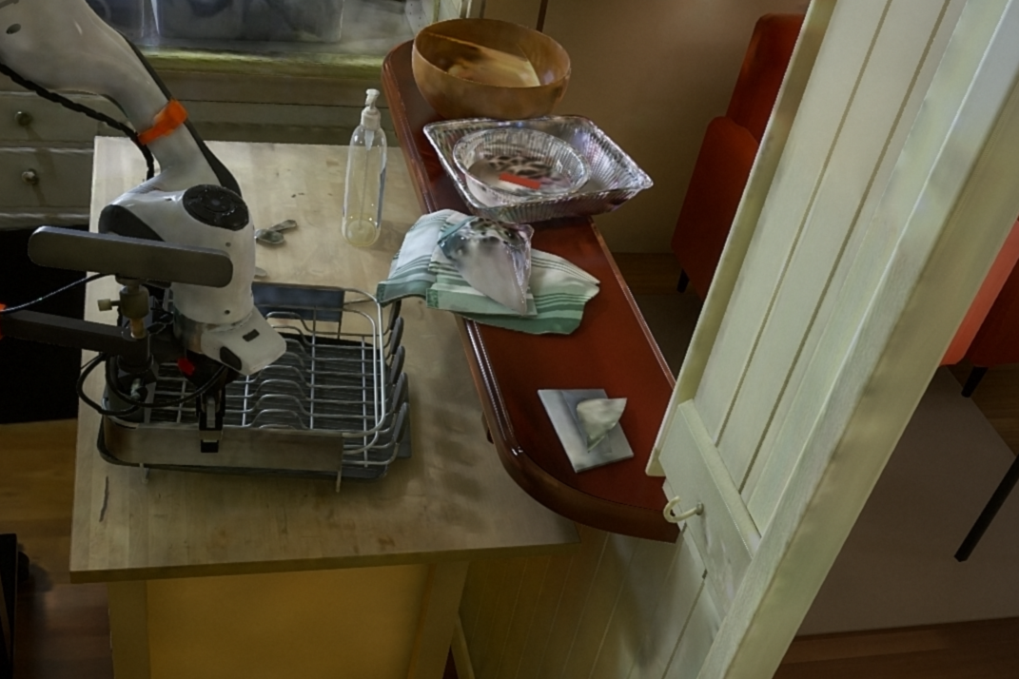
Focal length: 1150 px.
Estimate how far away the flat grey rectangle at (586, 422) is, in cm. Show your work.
Real span: about 8.9 cm
Edges: (556, 431), (622, 413)
Apparent span = sqrt((622 - 556)^2 + (431 - 413)^2) = 68 px
Depth = focal length * real span / apparent span = 1150 * 8.9 / 68 = 150.5 cm
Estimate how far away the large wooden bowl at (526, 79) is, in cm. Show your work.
Real span: about 28.7 cm
Edges: (413, 67), (570, 72)
Apparent span = sqrt((570 - 413)^2 + (72 - 67)^2) = 157 px
Depth = focal length * real span / apparent span = 1150 * 28.7 / 157 = 210.2 cm
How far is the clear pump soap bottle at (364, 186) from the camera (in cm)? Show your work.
Real span: about 20.5 cm
Edges: (358, 246), (370, 128)
Apparent span = sqrt((370 - 358)^2 + (246 - 128)^2) = 119 px
Depth = focal length * real span / apparent span = 1150 * 20.5 / 119 = 198.1 cm
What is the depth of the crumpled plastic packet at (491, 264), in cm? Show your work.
Real span: about 12.7 cm
Edges: (445, 256), (530, 271)
Apparent span = sqrt((530 - 445)^2 + (271 - 256)^2) = 86 px
Depth = focal length * real span / apparent span = 1150 * 12.7 / 86 = 169.8 cm
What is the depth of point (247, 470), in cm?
150.4
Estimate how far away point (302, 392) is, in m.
1.59
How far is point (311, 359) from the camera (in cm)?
170.7
